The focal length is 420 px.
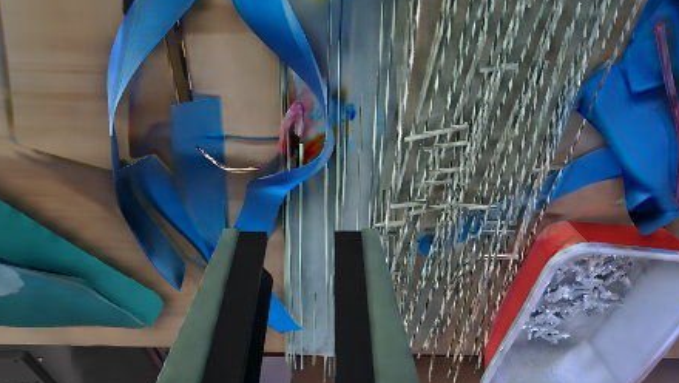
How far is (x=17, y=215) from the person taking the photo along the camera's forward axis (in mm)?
279

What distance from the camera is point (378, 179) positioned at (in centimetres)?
26.2

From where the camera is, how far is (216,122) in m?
0.247

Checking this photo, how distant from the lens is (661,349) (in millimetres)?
308

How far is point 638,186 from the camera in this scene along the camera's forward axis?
0.845ft

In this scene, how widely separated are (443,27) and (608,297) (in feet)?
0.843

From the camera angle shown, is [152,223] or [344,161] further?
[152,223]

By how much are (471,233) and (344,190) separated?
0.096 m

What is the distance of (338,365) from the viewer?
3.32 inches

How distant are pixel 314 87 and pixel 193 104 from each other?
7.4 cm

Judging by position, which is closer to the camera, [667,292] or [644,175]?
[644,175]

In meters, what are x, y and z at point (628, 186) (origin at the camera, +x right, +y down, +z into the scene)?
(0.173, -0.003, 0.257)

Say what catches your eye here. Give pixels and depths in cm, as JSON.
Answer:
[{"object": "open rectangular container", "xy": [604, 321], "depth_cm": 35.4}]

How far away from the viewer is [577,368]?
14.43 inches

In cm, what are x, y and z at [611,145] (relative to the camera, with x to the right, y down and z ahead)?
(15.7, -2.6, 24.6)

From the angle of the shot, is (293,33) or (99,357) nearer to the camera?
(293,33)

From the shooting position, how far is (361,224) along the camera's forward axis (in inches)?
11.44

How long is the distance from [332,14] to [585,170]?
185mm
